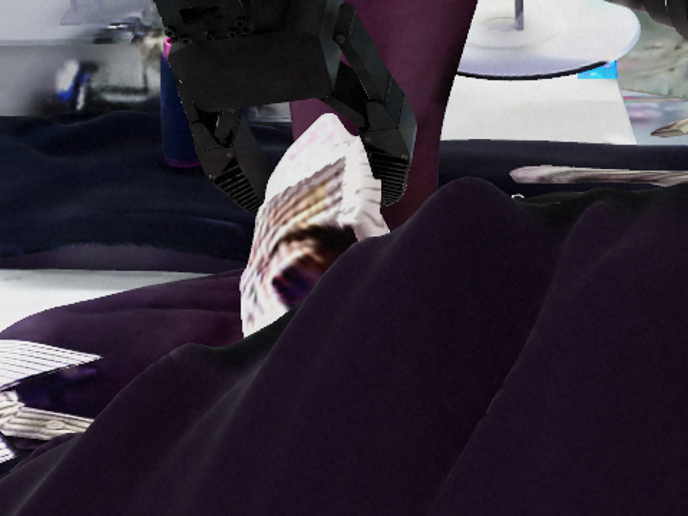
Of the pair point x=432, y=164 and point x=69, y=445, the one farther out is point x=432, y=164.
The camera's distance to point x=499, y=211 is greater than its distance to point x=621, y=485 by 10 cm.
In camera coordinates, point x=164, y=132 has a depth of 132 cm.
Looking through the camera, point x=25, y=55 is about 144 cm away.
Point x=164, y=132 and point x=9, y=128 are 17 cm apart.
